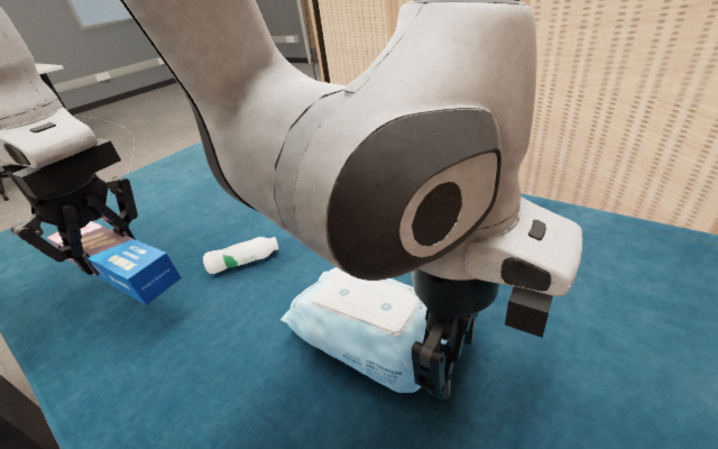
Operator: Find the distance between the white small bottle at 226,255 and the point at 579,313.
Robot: In the real scene, the white small bottle at 226,255 and the point at 579,313 are separated by 514 mm, point to point.
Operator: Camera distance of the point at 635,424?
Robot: The estimated depth of the point at 635,424 from the camera is 347 mm.
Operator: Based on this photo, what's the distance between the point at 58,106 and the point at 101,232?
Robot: In the real scene, the point at 58,106 and the point at 101,232 are separated by 193 mm, point to point.
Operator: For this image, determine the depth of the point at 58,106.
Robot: From the lens, the point at 58,106 is about 408 mm away.
